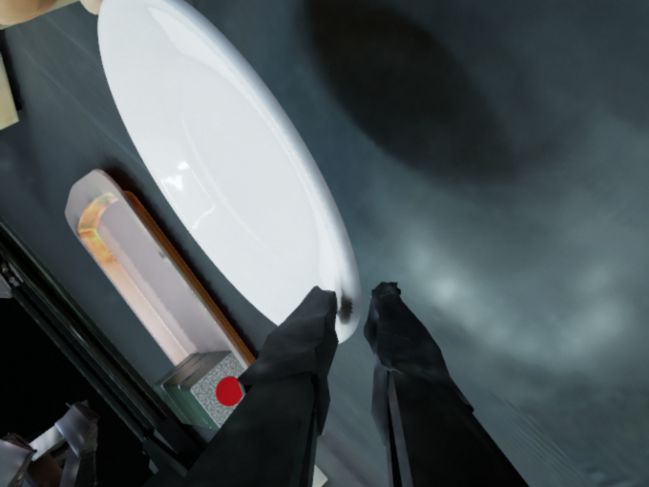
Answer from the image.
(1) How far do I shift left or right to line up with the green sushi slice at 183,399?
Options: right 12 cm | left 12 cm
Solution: left 12 cm
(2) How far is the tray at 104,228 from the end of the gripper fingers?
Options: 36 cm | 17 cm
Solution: 36 cm
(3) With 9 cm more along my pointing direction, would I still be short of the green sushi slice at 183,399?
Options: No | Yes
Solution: Yes
